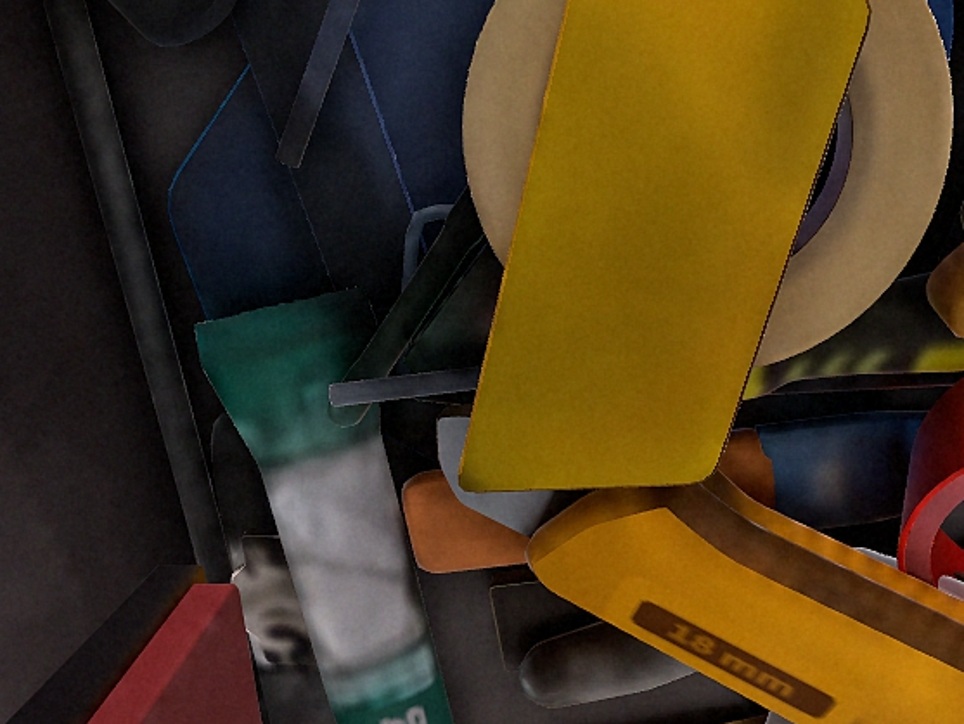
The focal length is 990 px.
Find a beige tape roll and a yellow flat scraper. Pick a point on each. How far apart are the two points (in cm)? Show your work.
Beige tape roll: pixel (904, 125), depth ≈ 14.6 cm
Yellow flat scraper: pixel (694, 181), depth ≈ 14.7 cm
Difference in the image plane ≈ 3.2 cm
Depth difference = 14.7 - 14.6 = 0.1 cm
Distance = sqrt(difference in the image plane^2 + depth difference^2) = sqrt(3.2^2 + 0.1^2) = 3.2 cm
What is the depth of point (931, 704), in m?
0.183
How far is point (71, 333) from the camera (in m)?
0.188
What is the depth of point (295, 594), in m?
0.225
